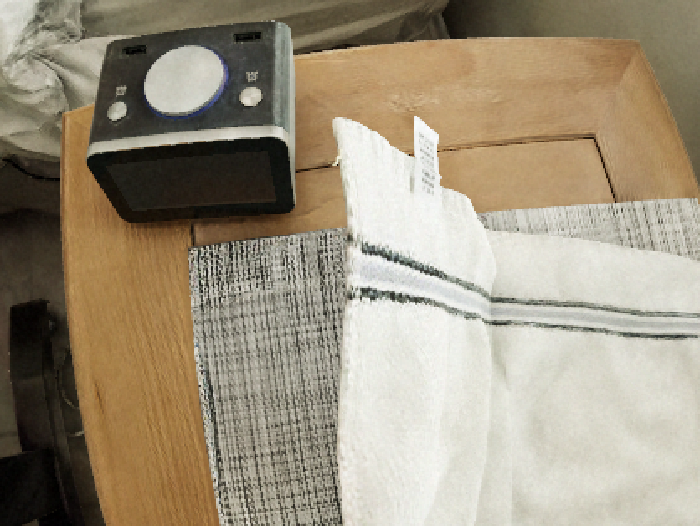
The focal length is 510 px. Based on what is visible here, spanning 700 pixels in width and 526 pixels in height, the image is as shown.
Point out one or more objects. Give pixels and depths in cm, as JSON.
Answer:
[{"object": "white striped cloth towel", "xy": [538, 412], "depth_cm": 25.4}, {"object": "black alarm clock", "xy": [173, 108], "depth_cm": 21.4}]

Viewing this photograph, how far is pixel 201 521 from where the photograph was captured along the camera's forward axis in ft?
0.775

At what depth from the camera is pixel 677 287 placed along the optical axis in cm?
27.1

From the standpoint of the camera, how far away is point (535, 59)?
30.9cm

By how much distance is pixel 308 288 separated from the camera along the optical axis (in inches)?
10.55

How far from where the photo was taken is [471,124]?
0.965 feet

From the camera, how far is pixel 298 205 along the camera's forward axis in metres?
0.280

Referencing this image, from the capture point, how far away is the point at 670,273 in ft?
0.895

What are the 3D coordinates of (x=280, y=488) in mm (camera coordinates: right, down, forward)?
(-36, 116, 242)

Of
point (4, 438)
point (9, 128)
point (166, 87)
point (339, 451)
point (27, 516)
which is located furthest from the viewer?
point (4, 438)

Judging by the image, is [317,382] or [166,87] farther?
[317,382]

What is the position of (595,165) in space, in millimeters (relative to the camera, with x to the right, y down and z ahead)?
(156, -65, 295)

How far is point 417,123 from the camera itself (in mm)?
193

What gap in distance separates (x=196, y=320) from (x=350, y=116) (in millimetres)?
146

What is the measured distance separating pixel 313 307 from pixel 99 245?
0.427 ft

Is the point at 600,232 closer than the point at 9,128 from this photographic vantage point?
Yes

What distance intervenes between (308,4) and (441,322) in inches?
20.29

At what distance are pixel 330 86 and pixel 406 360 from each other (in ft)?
0.655
